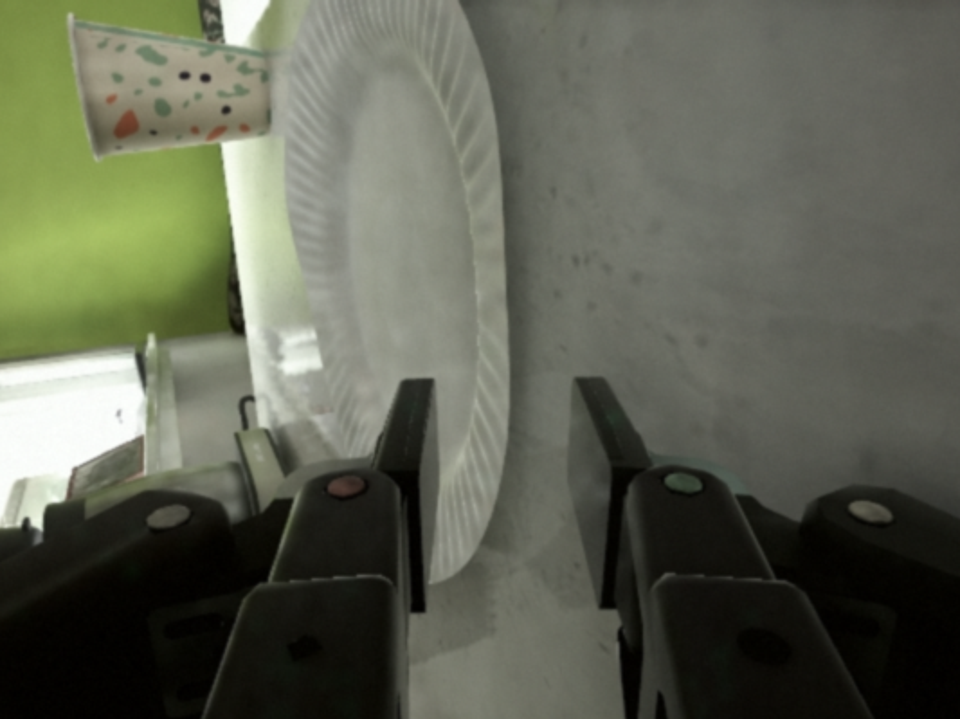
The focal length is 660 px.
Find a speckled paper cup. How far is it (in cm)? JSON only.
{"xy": [213, 85], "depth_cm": 42.5}
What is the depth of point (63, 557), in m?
0.062
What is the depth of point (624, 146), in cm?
12.5
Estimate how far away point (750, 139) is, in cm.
9.8
